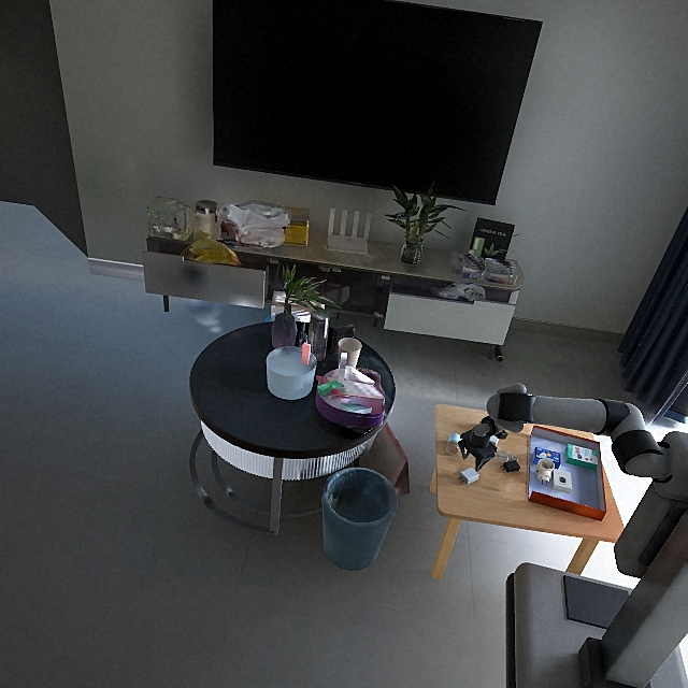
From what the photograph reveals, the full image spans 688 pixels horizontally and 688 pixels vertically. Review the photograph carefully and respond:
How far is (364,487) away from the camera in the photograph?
2.096 m

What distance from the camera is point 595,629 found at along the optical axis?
69.15 inches

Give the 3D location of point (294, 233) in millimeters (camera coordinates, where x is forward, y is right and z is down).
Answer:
(2966, -245, -541)

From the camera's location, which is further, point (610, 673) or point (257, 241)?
point (257, 241)

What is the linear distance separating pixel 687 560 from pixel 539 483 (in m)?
0.684

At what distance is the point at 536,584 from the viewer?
73.19 inches

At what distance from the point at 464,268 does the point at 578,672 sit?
5.789 ft

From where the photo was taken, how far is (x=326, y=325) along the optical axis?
2.172 m

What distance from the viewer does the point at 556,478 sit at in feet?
6.355

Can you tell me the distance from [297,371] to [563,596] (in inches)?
42.75

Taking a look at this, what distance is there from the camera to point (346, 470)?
6.735 feet

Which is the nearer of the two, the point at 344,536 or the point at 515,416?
the point at 515,416

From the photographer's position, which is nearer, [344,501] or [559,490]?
[559,490]

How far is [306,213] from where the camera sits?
9.828 ft

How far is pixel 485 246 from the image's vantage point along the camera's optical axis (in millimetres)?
3050

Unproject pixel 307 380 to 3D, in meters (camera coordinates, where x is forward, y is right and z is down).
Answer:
(2.036, -0.121, 0.121)

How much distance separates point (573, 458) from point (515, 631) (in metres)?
0.583
